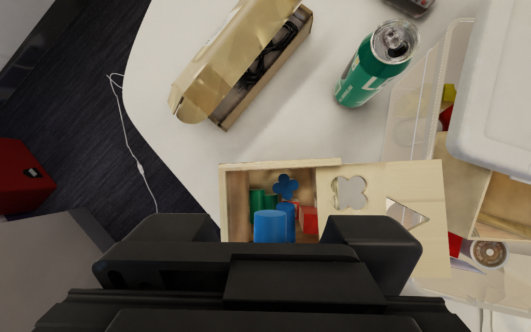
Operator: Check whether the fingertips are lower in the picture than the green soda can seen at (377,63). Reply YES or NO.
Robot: YES.
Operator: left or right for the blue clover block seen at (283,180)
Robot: Right.
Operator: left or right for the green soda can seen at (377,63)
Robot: Right.
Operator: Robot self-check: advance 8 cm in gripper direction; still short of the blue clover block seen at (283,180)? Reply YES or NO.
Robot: YES.
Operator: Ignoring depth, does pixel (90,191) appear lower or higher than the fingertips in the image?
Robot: Higher.
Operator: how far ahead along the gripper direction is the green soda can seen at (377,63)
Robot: 0.122 m.
